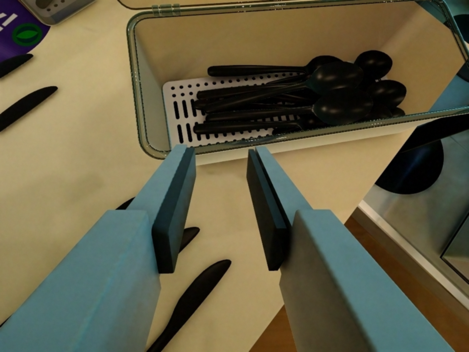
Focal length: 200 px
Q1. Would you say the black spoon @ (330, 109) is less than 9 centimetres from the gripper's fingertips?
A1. no

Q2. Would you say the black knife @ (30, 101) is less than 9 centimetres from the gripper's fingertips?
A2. no

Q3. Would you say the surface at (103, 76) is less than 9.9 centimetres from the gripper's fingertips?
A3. no

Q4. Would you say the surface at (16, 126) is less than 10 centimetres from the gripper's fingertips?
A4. no

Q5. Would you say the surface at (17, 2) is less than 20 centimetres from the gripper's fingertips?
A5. no

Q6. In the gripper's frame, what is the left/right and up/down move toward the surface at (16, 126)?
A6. left 18.5 centimetres, down 1.3 centimetres

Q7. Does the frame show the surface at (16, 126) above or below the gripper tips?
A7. above

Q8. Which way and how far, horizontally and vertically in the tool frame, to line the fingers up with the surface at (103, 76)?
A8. left 11.5 centimetres, up 2.6 centimetres

